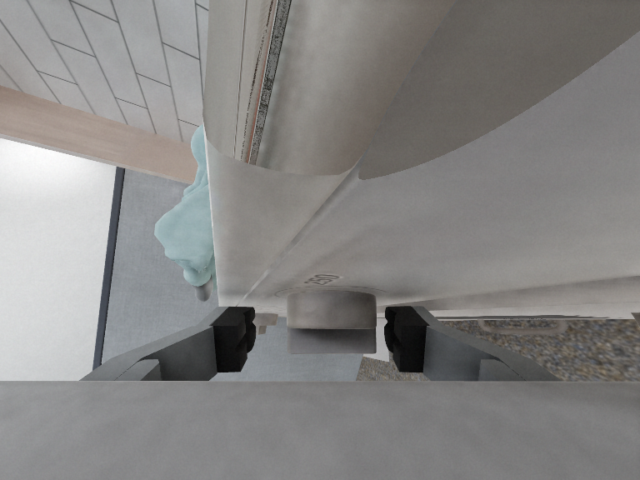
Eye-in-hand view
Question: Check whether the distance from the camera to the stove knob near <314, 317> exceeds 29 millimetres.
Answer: yes

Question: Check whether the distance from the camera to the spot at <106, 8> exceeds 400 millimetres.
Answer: no

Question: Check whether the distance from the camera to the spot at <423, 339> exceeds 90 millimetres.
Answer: no

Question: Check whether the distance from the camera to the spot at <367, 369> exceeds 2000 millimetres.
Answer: no

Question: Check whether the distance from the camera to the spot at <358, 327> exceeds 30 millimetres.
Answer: yes

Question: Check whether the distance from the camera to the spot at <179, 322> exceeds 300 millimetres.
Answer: yes

